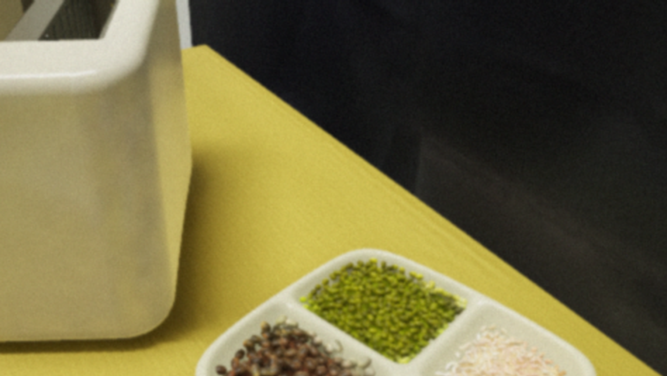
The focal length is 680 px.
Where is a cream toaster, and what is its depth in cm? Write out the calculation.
Location: (9, 207)
Opposite edges: (20, 18), (52, 340)
Size in the image = sqrt((52 - 20)**2 + (340 - 18)**2) = 324 px
Actual size ~ 16.9 cm
Distance from the camera = focal length * actual size / size in the image = 680 * 16.9 / 324 = 35.5 cm
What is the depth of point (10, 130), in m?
0.304
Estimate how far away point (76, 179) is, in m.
0.319
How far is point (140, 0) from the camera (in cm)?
36.7
